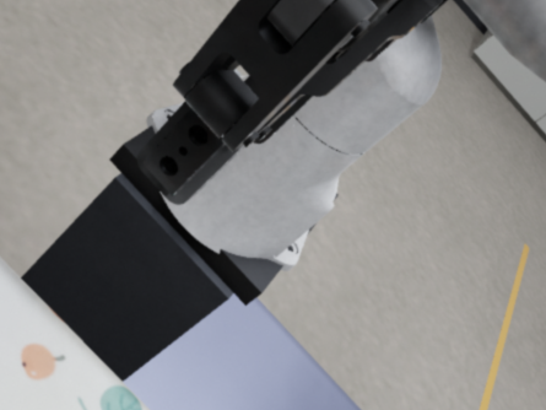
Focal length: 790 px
Tell me the distance from the camera to the spot at (46,403). Answer: The spot at (46,403) has a depth from the camera of 51.0 centimetres.
Along the viewing direction, how far away is the spot at (421,36)? Answer: In this image, the depth of the spot at (421,36) is roughly 56.6 centimetres.
The spot at (244,165) — depth? Answer: The spot at (244,165) appears at a camera distance of 62.7 centimetres.
